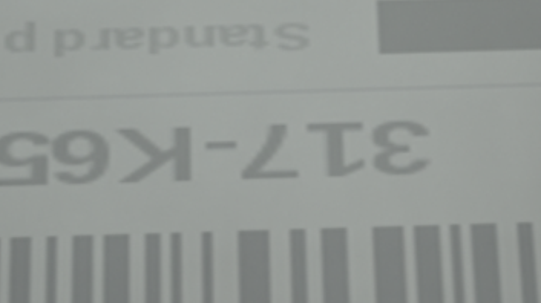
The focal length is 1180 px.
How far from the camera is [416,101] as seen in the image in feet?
0.26

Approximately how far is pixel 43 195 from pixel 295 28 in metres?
0.02

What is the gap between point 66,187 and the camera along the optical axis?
0.253 feet

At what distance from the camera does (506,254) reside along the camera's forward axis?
0.249ft

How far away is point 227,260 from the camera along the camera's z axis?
0.250 ft

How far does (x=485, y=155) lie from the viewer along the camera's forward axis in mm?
77

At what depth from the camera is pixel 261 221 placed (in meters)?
0.08

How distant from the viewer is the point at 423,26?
0.259 feet

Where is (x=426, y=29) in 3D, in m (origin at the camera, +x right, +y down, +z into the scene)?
(0.010, -0.008, 0.079)

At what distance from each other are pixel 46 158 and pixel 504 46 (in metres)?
0.03

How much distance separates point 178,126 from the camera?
7.8 cm

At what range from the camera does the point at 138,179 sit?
0.08m

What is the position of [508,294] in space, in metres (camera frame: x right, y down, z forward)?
(0.015, 0.009, 0.075)

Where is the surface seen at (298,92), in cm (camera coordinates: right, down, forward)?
(0.2, -0.4, 7.8)
